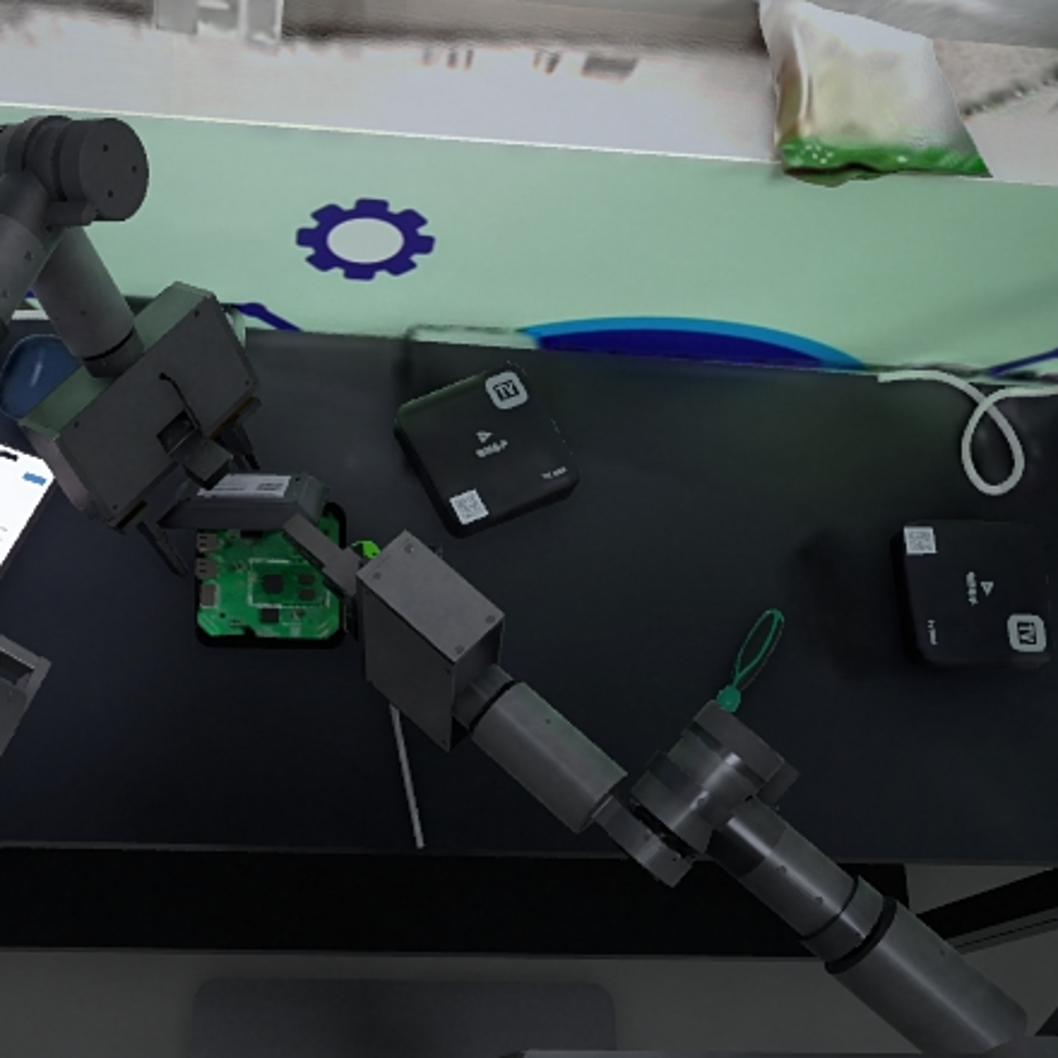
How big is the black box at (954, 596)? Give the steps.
Real size ≈ 11.3 cm
Edge pixels: (897, 596), (1047, 596)
Size in pixels = 1047 − 897 = 150 px
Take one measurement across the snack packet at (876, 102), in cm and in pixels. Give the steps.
Real size ≈ 10.6 cm
Edge pixels: (871, 19), (881, 177)
Size in pixels = √((881 − 871)² + (177 − 19)²) = 158 px
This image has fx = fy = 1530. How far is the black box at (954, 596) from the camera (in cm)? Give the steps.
Distance from the camera = focal length × real size ÷ size in pixels = 1530 × 11.3 ÷ 150 = 115.3 cm
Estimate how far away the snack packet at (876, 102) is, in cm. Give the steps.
Distance from the camera = focal length × real size ÷ size in pixels = 1530 × 10.6 ÷ 158 = 102.6 cm
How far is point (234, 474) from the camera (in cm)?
108.7
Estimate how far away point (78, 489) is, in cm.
101.6
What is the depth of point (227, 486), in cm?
105.7
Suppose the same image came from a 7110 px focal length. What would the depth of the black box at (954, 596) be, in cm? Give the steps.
Distance from the camera = focal length × real size ÷ size in pixels = 7110 × 11.3 ÷ 150 = 535.6 cm
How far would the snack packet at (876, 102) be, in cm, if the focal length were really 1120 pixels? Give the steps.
Distance from the camera = focal length × real size ÷ size in pixels = 1120 × 10.6 ÷ 158 = 75.1 cm
